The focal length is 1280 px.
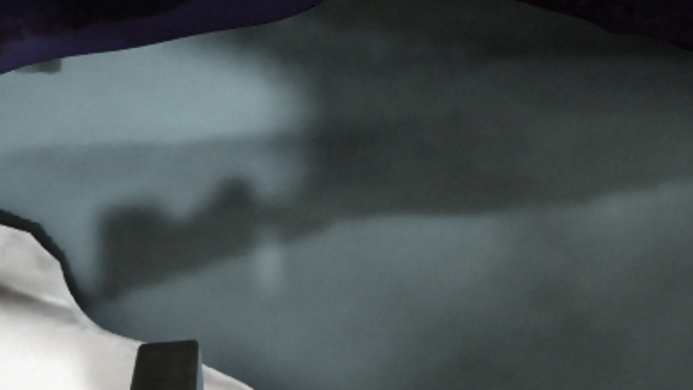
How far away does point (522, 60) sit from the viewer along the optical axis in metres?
0.275

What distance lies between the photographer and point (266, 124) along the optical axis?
0.925ft

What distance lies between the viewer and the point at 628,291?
263 mm

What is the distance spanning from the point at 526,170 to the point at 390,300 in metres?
0.039

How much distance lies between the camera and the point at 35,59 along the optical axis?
21.2 centimetres

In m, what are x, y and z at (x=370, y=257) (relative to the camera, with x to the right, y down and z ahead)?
(0.005, 0.013, 0.268)

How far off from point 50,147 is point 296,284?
6.5cm

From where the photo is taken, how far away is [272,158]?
10.90 inches

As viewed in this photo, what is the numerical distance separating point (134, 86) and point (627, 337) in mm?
119

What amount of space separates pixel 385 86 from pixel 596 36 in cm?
4.7

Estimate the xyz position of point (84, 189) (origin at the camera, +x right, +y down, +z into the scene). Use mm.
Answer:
(-57, -1, 278)

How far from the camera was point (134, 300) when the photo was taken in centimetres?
26.8

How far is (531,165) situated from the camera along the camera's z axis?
10.59 inches

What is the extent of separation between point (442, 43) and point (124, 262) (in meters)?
0.083

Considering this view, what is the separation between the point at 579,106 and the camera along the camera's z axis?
27.0 centimetres

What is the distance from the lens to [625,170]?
0.876 feet

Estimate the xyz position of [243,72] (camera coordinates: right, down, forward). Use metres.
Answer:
(-0.023, -0.027, 0.282)

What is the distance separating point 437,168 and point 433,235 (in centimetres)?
1.5
